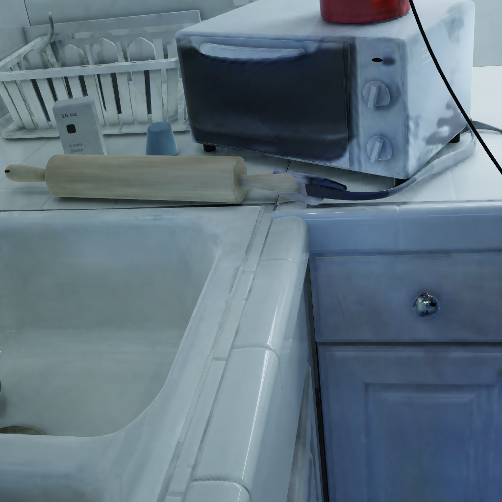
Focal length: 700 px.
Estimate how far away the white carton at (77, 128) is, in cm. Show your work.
Actual span ≈ 6.6 cm
Endpoints: (58, 133), (99, 123)
Apparent span = √((99 − 58)² + (133 − 123)²) = 42 px
Distance from the camera = focal length × actual span / apparent span = 700 × 6.6 / 42 = 110.0 cm
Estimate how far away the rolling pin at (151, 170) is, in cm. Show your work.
Actual span ≈ 5.9 cm
Endpoints: (151, 199), (152, 155)
Apparent span = √((152 − 151)² + (199 − 155)²) = 44 px
Distance from the camera = focal length × actual span / apparent span = 700 × 5.9 / 44 = 93.9 cm
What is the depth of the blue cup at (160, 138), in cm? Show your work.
Actual span ≈ 4.4 cm
Endpoints: (146, 138), (174, 138)
Apparent span = 174 − 146 = 28 px
Distance from the camera = focal length × actual span / apparent span = 700 × 4.4 / 28 = 110.0 cm
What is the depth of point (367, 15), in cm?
87.8
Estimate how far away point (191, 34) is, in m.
0.991
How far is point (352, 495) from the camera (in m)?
1.113
